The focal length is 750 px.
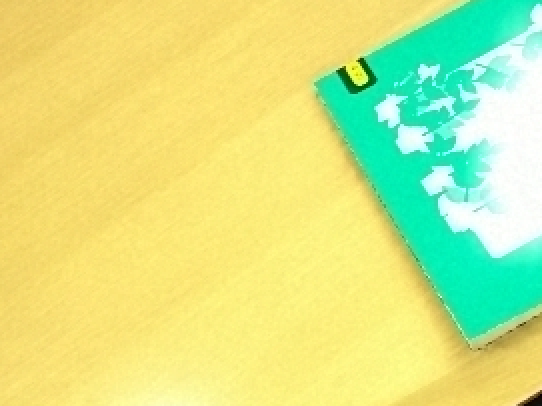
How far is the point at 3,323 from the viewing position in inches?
17.85

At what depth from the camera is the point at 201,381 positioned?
39.7cm

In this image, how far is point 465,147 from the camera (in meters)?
0.399

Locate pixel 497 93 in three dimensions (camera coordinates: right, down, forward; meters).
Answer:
(0.126, -0.062, 0.409)

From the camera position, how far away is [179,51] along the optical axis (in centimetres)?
50.7

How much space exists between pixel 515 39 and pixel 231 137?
0.176m

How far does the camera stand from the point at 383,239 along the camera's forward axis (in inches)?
15.73

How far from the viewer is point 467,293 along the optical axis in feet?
1.163

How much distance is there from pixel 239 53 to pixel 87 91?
10.2cm

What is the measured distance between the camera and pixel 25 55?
54.8cm

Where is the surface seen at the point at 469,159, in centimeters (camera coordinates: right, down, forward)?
(10.6, -2.4, 39.4)

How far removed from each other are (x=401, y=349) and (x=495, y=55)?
0.584 ft

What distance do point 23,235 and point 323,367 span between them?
207mm

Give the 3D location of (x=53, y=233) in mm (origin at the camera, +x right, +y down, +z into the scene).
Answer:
(-126, 19, 472)

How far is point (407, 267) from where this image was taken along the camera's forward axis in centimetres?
38.8

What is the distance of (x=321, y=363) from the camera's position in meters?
0.380
